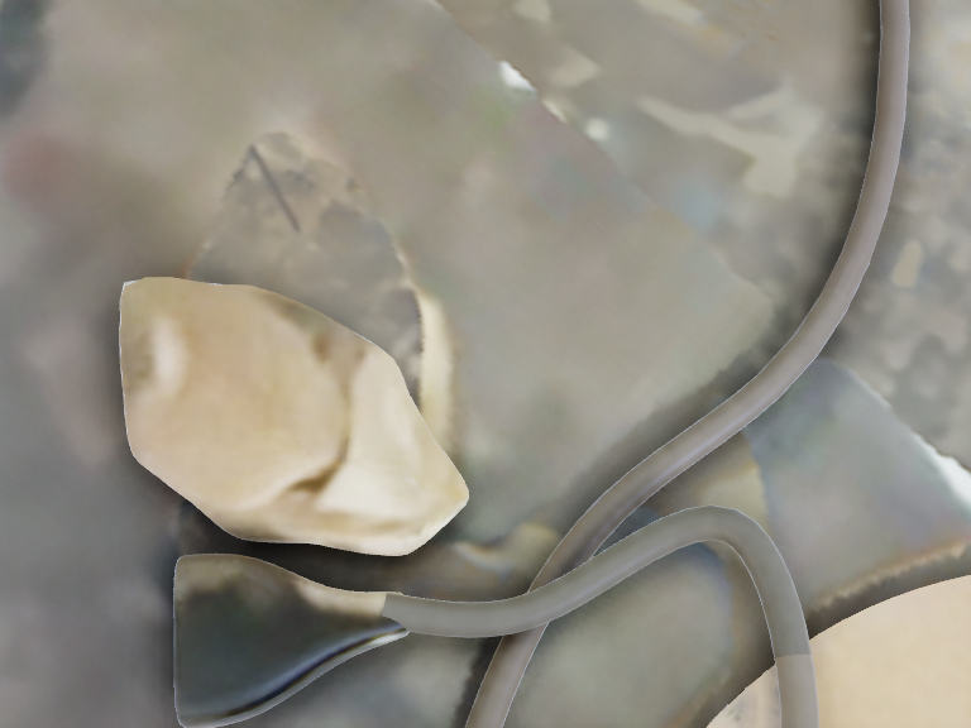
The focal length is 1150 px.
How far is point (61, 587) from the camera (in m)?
0.229
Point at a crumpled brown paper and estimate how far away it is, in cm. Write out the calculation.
Pixel: (218, 393)
Opposite edges: (123, 399), (430, 433)
Span in pixels = √((430 − 123)² + (433 − 399)²) = 309 px
True span ≈ 6.1 cm
Distance from the camera = focal length × true span / span in pixels = 1150 × 6.1 / 309 = 22.7 cm
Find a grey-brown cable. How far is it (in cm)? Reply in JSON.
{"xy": [764, 384], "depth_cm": 24.0}
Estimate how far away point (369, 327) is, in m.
0.252
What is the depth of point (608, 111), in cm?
27.5
